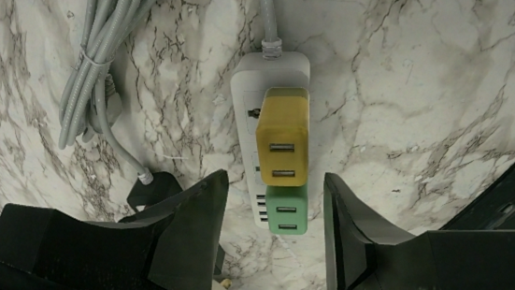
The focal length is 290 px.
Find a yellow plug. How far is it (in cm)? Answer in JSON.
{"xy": [292, 104], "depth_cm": 15.3}
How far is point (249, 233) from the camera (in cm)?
33.9
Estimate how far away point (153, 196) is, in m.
0.250
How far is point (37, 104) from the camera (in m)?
0.205
